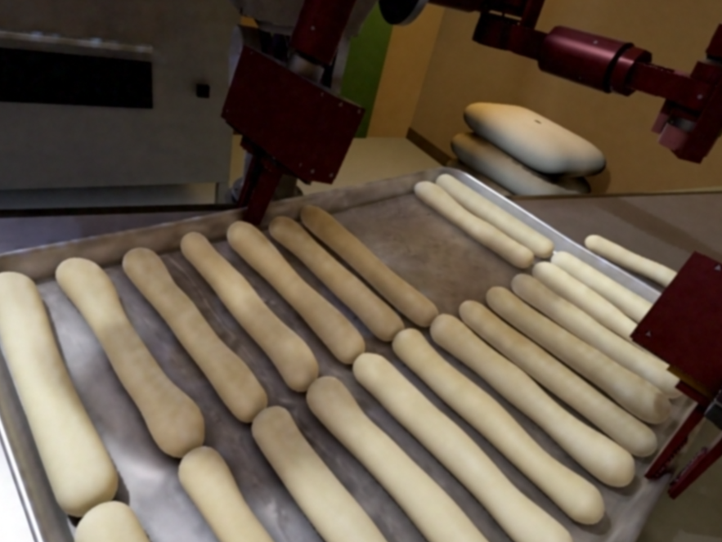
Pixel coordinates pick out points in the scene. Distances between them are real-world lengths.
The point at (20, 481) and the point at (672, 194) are 130.5 cm apart.
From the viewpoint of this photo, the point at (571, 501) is 34.3 cm away.
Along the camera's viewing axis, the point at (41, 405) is 30.1 cm out.
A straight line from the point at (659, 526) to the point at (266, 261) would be 41.1 cm long.
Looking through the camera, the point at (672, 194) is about 111.4 cm away.
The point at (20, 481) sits 26.1 cm from the camera.
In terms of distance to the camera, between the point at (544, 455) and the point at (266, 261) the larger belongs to the point at (266, 261).
